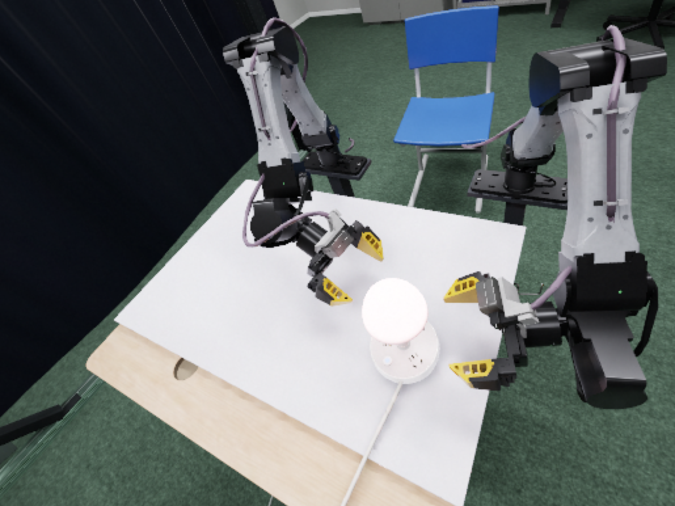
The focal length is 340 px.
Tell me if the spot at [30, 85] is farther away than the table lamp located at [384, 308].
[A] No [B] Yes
B
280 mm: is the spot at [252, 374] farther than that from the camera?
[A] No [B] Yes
B
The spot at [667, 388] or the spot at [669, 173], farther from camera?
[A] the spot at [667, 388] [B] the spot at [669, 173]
B
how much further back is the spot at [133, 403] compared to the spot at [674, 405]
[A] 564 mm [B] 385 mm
A
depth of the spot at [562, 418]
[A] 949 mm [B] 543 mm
A
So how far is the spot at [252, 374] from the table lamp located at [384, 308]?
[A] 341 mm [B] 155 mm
A
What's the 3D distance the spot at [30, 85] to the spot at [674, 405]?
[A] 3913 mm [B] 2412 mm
B
